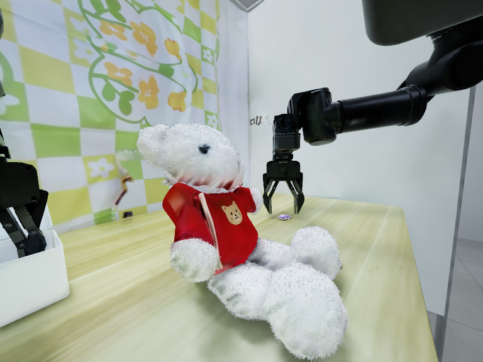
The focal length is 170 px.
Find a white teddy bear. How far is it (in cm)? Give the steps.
Pixel: (307, 275)
Edge pixels: (136, 143), (343, 337)
Size in pixels = √((343 − 136)² + (337 − 143)²) = 284 px
Actual size ≈ 23.0 cm
Distance = focal length × actual size / size in pixels = 170 × 23.0 / 284 = 13.8 cm
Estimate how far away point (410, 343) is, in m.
0.138
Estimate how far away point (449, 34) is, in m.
0.322
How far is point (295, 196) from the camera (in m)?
0.422
